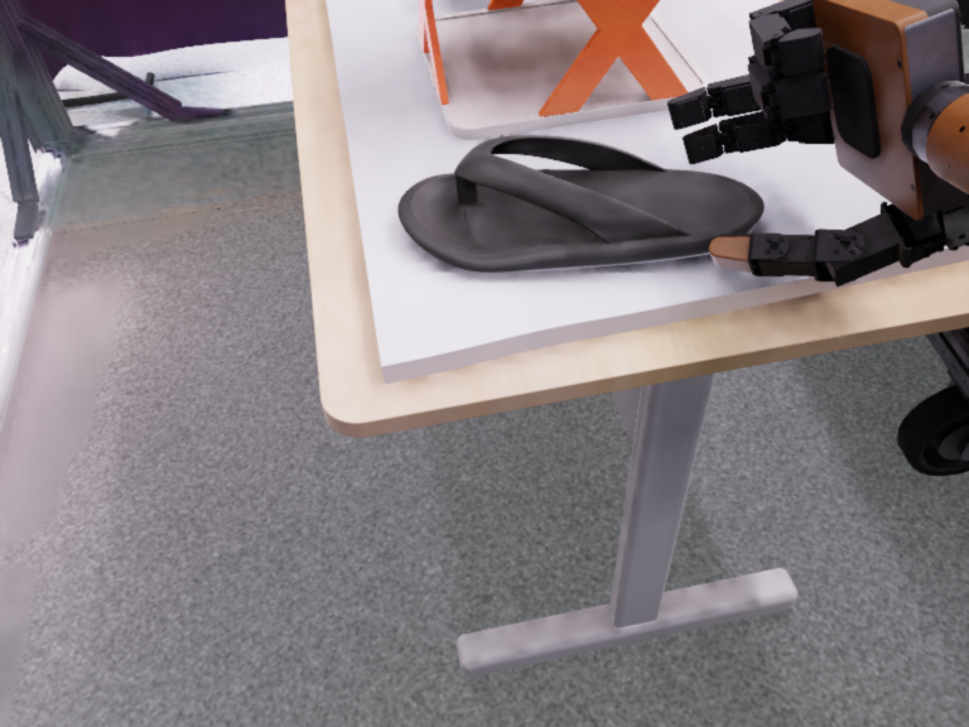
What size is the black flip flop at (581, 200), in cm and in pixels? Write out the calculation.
Physical span ≈ 28.5 cm
Edges: (397, 208), (758, 193)
Apparent span = √((758 − 397)² + (208 − 193)²) = 361 px
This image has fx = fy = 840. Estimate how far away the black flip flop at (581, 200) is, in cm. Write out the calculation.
Distance = focal length × physical span ÷ apparent span = 840 × 28.5 ÷ 361 = 66.3 cm
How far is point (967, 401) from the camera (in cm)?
112.9
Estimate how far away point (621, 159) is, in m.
0.678
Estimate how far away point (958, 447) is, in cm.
117.6
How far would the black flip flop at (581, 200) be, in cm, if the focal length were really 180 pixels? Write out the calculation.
Distance = focal length × physical span ÷ apparent span = 180 × 28.5 ÷ 361 = 14.2 cm
